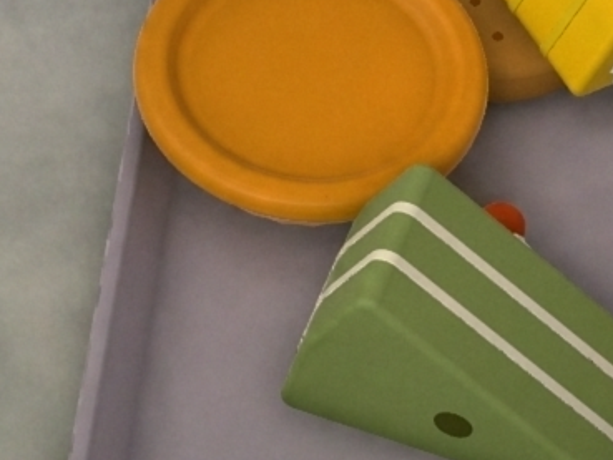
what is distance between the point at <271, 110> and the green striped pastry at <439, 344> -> 0.062 m
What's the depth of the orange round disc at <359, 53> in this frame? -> 0.641 m
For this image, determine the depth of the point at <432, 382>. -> 0.600 m
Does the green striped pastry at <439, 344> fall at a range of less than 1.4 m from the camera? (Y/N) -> Y
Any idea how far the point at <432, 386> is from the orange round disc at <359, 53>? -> 0.071 m
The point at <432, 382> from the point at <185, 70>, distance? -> 0.078 m
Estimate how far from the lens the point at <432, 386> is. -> 0.601 m
